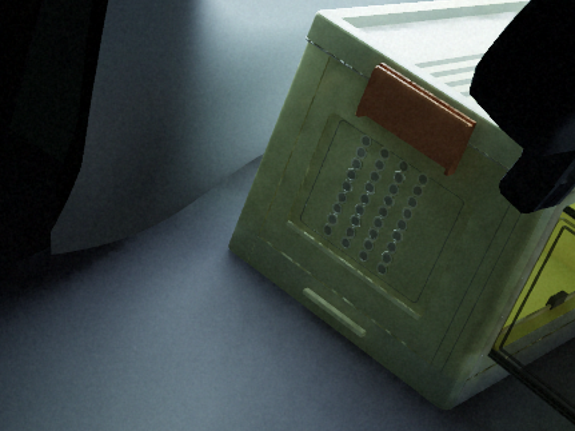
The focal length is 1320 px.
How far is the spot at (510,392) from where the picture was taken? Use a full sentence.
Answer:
The depth at the spot at (510,392) is 817 millimeters.
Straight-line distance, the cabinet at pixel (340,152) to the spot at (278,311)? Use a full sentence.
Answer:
As the crow flies, the cabinet at pixel (340,152) to the spot at (278,311) is 104 millimeters.
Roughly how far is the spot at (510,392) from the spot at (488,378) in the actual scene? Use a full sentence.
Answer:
The vector from the spot at (510,392) to the spot at (488,378) has a length of 25 millimeters.
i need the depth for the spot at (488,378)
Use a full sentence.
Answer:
Along the camera's viewing axis, the spot at (488,378) is 801 millimeters out.
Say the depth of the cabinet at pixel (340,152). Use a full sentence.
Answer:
The estimated depth of the cabinet at pixel (340,152) from the camera is 785 millimeters.
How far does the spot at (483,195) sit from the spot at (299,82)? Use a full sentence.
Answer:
The segment joining the spot at (299,82) and the spot at (483,195) has a length of 137 millimeters.
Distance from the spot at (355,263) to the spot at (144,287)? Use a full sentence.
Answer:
From the spot at (144,287) to the spot at (355,263) it is 126 millimeters.
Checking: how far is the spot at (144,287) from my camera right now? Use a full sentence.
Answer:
The estimated depth of the spot at (144,287) from the camera is 775 millimeters.
